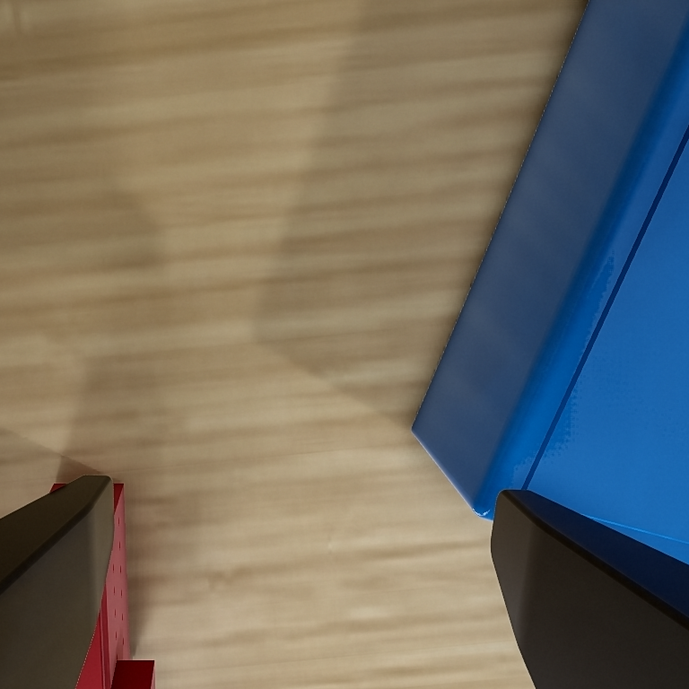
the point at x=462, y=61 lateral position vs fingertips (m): right: 0.034
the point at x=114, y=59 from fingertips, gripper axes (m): left: 0.035, up: 0.066, forward: 0.062
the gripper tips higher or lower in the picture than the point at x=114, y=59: lower
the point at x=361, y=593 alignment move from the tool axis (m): right: 0.019, down: 0.053
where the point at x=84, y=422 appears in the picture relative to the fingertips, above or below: above
